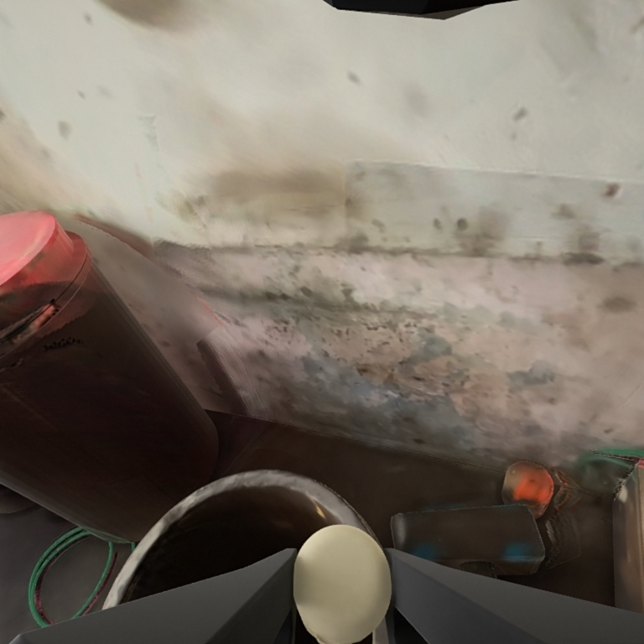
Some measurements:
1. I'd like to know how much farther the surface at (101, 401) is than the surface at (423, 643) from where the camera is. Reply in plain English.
That's about 152 mm.
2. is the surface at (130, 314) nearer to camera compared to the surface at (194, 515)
No
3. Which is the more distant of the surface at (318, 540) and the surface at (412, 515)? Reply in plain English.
The surface at (412, 515) sits farther back.
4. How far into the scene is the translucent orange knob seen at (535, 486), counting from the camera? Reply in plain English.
253 mm.
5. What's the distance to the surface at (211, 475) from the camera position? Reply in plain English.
The depth is 342 mm.
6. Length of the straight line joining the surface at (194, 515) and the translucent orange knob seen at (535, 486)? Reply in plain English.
I'd say 210 mm.
